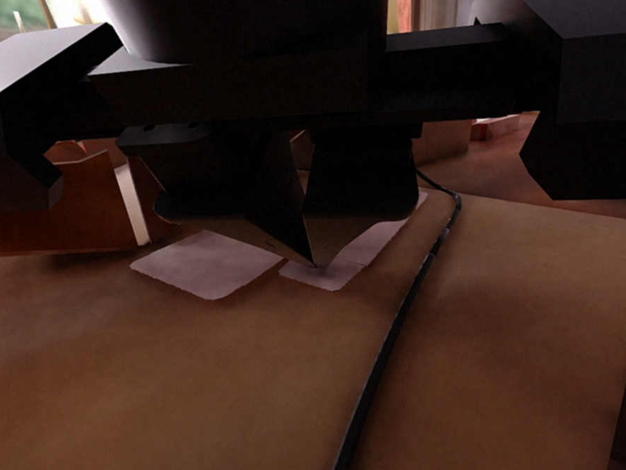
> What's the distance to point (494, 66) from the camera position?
I'd estimate 63 mm.
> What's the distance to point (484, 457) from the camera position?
I'd estimate 66 mm.
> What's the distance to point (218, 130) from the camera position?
I'd estimate 68 mm.
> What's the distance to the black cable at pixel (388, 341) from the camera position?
I'd estimate 95 mm.
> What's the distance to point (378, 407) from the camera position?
I'd estimate 79 mm.
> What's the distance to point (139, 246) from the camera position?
I'd estimate 190 mm.
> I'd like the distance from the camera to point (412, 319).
Its depth is about 110 mm.
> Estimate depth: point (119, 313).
Close to 130 mm.
